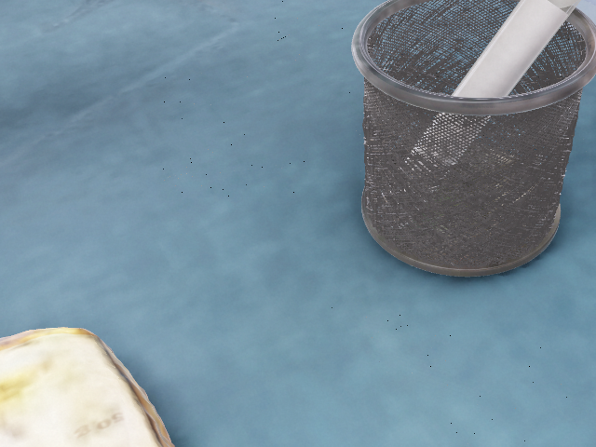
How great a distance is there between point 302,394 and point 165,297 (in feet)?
0.249

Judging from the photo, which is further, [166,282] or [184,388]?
[166,282]

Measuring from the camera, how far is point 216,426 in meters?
0.252

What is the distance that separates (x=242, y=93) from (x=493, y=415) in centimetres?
23.5

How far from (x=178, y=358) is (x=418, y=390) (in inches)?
3.61

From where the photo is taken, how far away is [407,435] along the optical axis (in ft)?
0.797

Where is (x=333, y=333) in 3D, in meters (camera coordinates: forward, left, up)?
(0.277, -0.014, -0.043)

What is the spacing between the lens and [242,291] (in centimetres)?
29.7

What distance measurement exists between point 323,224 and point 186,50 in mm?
185

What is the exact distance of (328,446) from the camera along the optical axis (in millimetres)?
242

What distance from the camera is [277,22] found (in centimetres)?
46.5

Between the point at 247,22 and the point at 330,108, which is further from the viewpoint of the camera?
the point at 247,22

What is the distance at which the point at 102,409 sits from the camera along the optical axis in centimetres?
21.7

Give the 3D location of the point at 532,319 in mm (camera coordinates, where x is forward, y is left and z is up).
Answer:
(274, -90, -37)

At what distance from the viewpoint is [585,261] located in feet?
0.963

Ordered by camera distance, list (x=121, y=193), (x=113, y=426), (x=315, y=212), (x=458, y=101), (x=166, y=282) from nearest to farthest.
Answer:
(x=113, y=426) < (x=458, y=101) < (x=166, y=282) < (x=315, y=212) < (x=121, y=193)

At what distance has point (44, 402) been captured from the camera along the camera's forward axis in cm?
22.1
